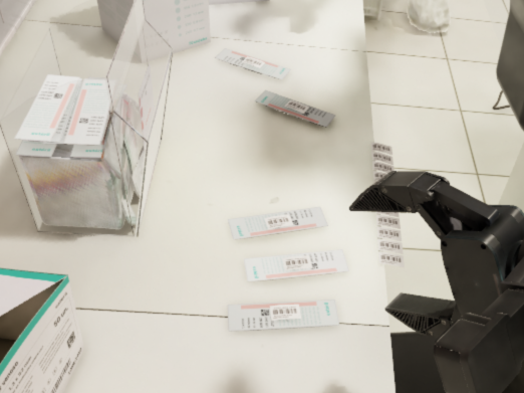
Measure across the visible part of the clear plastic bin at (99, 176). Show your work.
Real size ~ 17.1 cm
Edge pixels: (11, 99), (163, 119)
Size in the image = sqrt((163 - 11)**2 + (119 - 99)**2) = 153 px
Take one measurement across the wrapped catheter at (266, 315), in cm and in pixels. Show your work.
Real size ~ 12.3 cm
Edge pixels: (228, 318), (337, 312)
Size in the image = sqrt((337 - 228)**2 + (318 - 312)**2) = 109 px
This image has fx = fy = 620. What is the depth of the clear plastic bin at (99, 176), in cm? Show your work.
Distance from the camera = focal length * real size / size in the image = 620 * 17.1 / 153 = 69.3 cm
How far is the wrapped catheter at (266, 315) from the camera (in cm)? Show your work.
Distance from the camera = focal length * real size / size in the image = 620 * 12.3 / 109 = 70.0 cm
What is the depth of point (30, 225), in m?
0.756
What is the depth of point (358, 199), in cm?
52.7
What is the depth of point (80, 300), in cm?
69.4
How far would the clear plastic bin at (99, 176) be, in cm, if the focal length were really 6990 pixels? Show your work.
Distance from the camera = focal length * real size / size in the image = 6990 * 17.1 / 153 = 781.2 cm
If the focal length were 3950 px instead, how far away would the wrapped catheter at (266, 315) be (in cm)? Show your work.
Distance from the camera = focal length * real size / size in the image = 3950 * 12.3 / 109 = 445.7 cm
